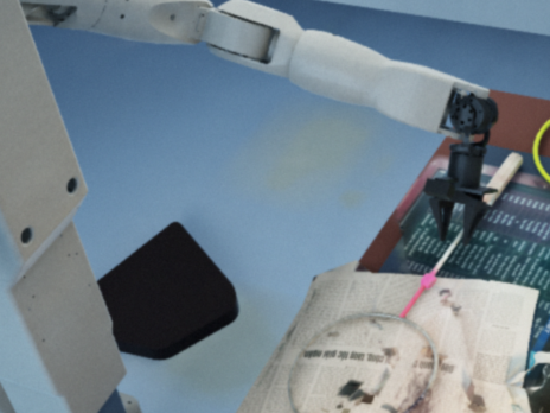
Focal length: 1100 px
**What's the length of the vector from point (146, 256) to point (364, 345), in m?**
Estimated: 1.64 meters.

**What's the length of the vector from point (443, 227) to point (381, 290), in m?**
Estimated: 0.16 meters.

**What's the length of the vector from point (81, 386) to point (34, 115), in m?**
Estimated: 0.57 meters.

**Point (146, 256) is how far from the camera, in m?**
About 3.30 meters.

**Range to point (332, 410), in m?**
About 1.67 meters.

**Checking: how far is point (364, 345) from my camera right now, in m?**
Point (364, 345) sits about 1.75 meters away.

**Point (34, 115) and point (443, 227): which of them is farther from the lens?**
Point (443, 227), by depth.

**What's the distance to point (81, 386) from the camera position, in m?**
It's about 1.95 meters away.

